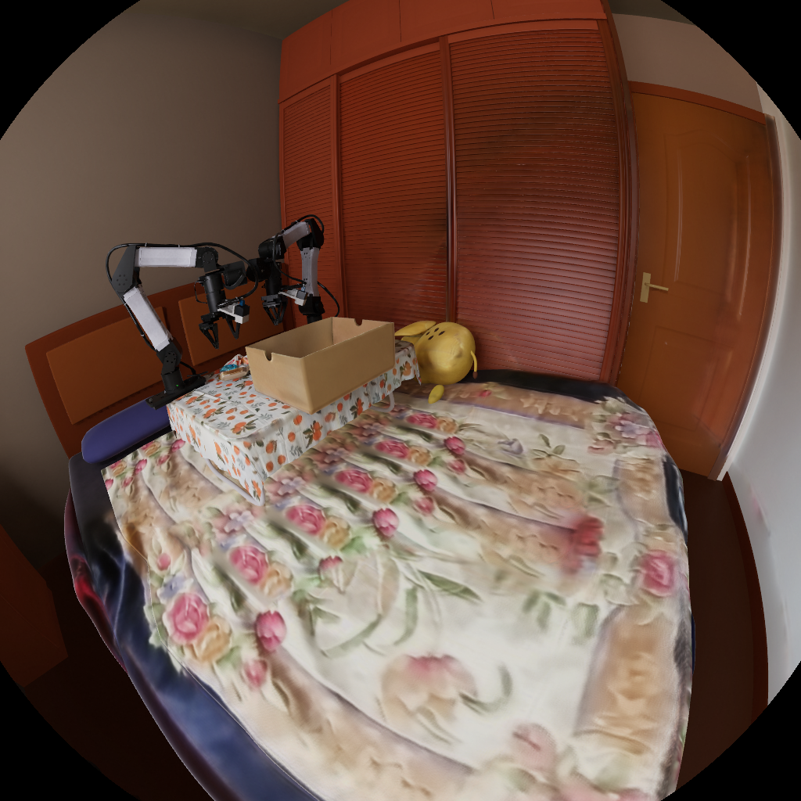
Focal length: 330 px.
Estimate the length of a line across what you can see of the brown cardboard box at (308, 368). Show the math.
Actual span: about 38.9 cm
Opposite edges: (254, 387), (394, 340)
Span in the image = sqrt((394 - 254)^2 + (387 - 340)^2) = 148 px
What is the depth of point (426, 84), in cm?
100.4
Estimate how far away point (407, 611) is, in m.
0.536
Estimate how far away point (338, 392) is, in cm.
74.0
